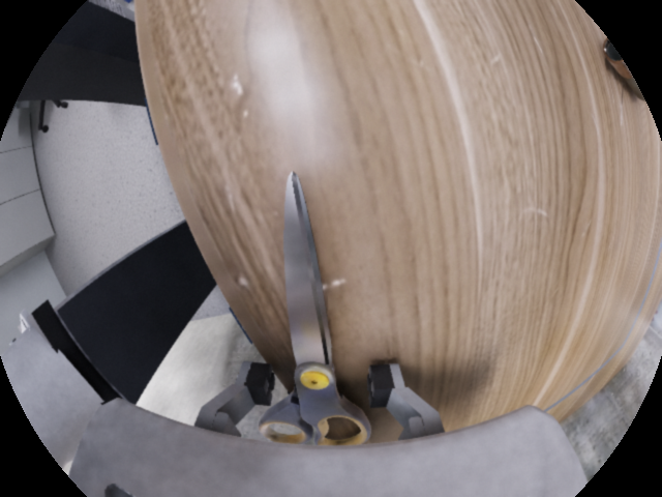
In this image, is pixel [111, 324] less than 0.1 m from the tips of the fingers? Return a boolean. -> False
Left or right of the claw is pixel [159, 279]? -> Left.
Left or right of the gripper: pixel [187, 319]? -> Left.
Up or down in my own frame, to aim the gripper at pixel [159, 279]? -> Down.
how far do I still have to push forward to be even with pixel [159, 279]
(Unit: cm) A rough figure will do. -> 17 cm.
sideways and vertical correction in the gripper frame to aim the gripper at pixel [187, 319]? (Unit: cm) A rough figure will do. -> Left by 23 cm, down by 13 cm.
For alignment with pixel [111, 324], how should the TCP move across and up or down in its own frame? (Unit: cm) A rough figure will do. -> Left by 25 cm, down by 5 cm.
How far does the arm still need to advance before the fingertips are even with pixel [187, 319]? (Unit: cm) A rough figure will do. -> 18 cm.
